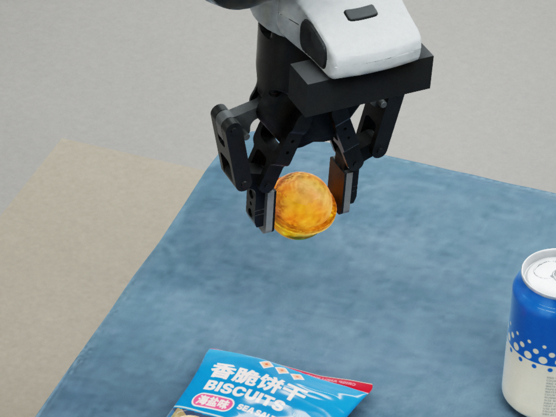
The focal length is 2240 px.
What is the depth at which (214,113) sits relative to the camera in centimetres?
148.6

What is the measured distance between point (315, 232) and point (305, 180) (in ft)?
0.12

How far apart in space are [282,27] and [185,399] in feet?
0.91

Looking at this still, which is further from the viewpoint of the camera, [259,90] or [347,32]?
[259,90]

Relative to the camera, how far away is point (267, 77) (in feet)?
4.82

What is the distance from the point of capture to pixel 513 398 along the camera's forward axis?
1.56 m

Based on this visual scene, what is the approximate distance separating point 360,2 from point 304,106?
7.5 cm

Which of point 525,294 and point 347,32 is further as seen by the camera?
point 525,294

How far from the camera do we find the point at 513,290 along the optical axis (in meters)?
1.52

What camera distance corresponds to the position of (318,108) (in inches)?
55.40

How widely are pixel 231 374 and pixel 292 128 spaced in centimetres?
18.4

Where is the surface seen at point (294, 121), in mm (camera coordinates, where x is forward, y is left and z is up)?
(1488, -11, 58)

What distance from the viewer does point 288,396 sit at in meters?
1.53

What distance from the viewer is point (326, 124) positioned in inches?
59.51

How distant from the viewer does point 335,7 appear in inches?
55.21

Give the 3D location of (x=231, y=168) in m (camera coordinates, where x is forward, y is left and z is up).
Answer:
(1.498, 0.031, 0.027)

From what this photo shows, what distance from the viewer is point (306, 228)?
1.55 metres

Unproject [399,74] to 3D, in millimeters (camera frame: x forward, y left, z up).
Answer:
(1422, -77, 85)

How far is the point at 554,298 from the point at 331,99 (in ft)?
0.72

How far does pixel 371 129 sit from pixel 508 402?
0.702 feet
